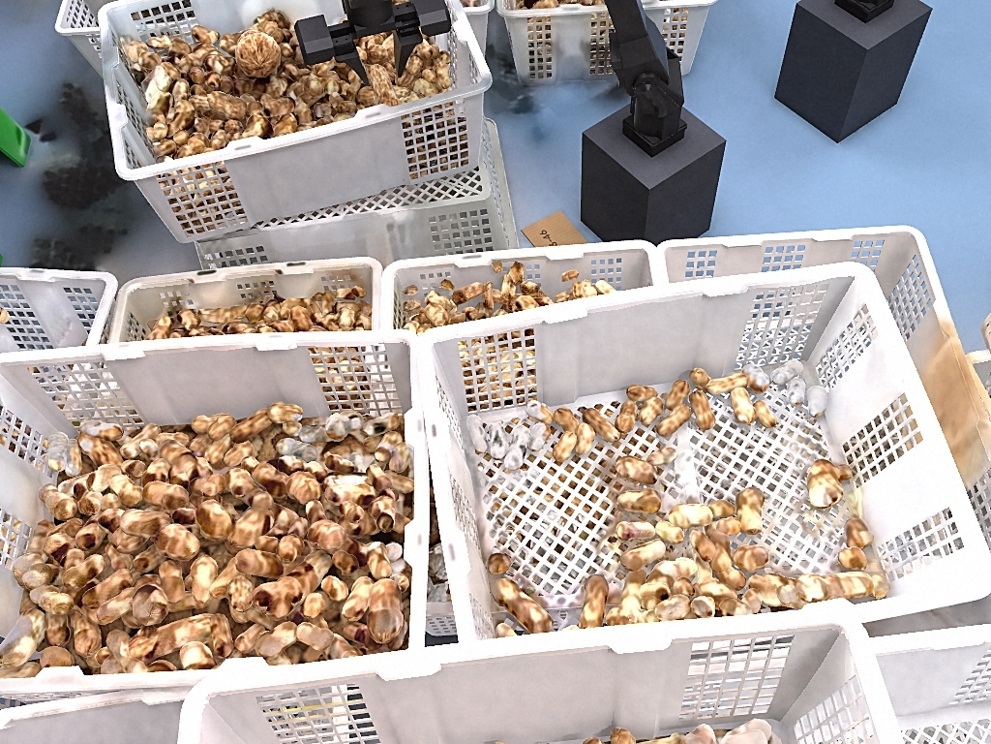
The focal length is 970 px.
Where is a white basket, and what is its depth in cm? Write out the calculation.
Location: (630, 676)
Endpoints: (210, 675), (881, 675)
Span in pixels = 881 − 210 = 671 px
Real span ≈ 45.9 cm
Distance = focal length × real span ÷ span in pixels = 970 × 45.9 ÷ 671 = 66.4 cm
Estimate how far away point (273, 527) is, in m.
1.03
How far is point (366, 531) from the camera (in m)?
1.01
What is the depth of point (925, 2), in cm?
173.5
